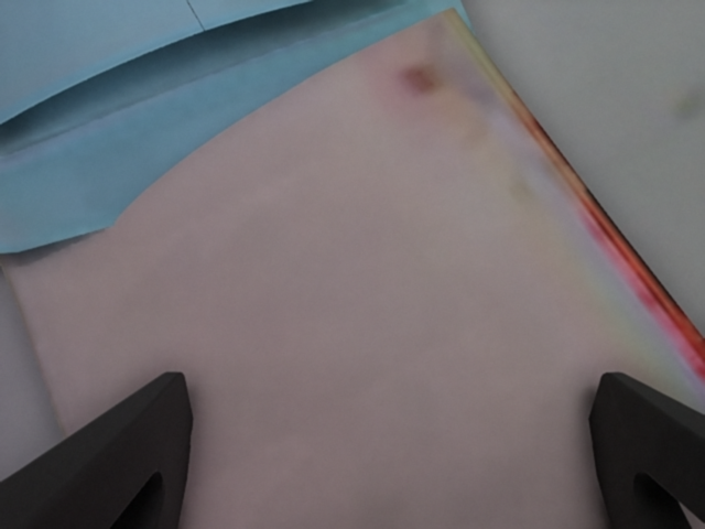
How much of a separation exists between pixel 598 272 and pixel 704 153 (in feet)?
0.134

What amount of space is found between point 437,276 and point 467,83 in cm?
4.3

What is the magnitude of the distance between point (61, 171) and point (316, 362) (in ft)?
0.193

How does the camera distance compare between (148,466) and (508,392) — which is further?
(508,392)

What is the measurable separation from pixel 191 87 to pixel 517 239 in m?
0.069

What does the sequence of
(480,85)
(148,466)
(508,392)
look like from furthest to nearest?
1. (480,85)
2. (508,392)
3. (148,466)

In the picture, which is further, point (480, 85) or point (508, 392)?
point (480, 85)

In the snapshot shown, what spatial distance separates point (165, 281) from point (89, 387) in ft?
0.072

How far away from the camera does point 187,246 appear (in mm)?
99

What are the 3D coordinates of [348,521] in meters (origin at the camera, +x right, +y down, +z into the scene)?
(-0.001, 0.040, 0.082)

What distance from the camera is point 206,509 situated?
0.274 feet

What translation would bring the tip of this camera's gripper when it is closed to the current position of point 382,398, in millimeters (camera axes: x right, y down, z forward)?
(-1, 0, 2)

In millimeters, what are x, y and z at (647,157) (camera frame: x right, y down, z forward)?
(62, -23, 111)

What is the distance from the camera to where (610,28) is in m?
0.123

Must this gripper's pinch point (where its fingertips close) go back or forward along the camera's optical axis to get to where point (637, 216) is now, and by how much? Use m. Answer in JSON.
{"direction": "forward", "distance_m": 0.019}

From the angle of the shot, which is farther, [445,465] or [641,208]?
[641,208]

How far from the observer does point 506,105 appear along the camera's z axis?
0.109m

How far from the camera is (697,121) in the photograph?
114 mm

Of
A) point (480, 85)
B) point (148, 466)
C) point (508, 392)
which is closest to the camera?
point (148, 466)

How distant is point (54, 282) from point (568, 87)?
11.3 cm

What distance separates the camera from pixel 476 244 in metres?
0.099

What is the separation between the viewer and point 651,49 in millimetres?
121

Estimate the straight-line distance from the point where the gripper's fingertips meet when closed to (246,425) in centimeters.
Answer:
2.5

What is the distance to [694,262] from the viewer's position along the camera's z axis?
0.103 m

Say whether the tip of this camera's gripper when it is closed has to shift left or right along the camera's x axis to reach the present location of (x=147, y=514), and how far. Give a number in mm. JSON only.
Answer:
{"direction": "left", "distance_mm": 35}

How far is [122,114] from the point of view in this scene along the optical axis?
100 millimetres

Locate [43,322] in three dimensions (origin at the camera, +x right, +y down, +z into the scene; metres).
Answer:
(-0.055, 0.010, 0.094)
